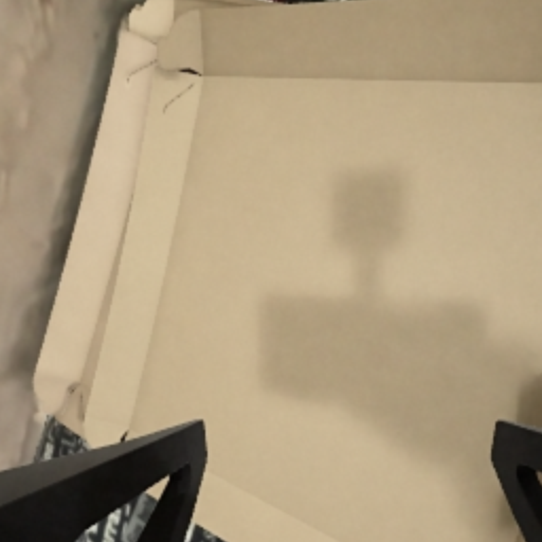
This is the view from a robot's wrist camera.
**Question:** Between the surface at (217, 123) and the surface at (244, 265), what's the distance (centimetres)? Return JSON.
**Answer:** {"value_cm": 12.4}

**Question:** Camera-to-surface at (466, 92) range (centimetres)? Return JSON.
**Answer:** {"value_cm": 24.7}

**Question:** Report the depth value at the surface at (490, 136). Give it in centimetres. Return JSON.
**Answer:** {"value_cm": 23.6}

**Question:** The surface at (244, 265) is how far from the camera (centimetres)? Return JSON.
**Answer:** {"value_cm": 32.2}

